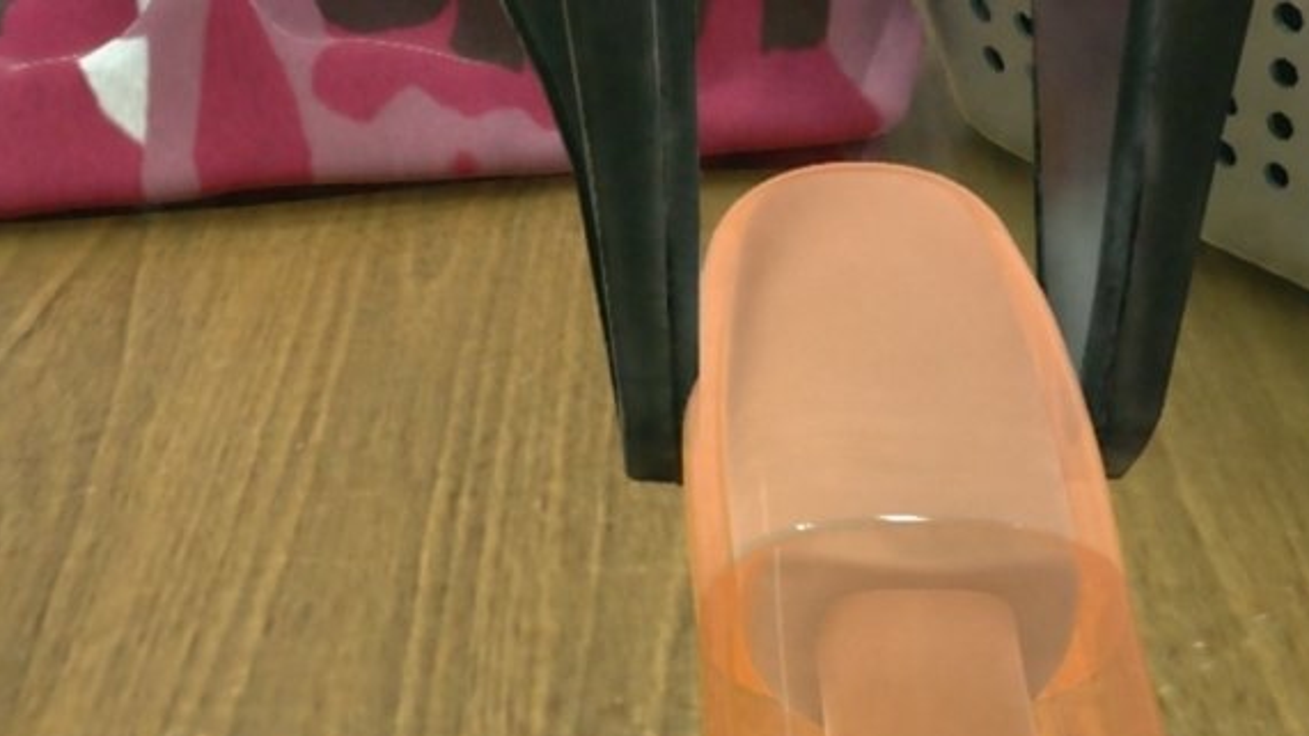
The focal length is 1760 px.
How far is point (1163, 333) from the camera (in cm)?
11.4
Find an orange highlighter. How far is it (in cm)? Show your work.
Location: (858, 349)
Edges: (688, 405), (1070, 360)
Apparent size = √((1070 - 688)² + (405 - 360)²) = 385 px
Physical size ≈ 2.5 cm
Depth = focal length · physical size / apparent size = 1760 · 2.5 / 385 = 11.4 cm
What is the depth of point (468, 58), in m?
0.424
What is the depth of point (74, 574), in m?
0.303
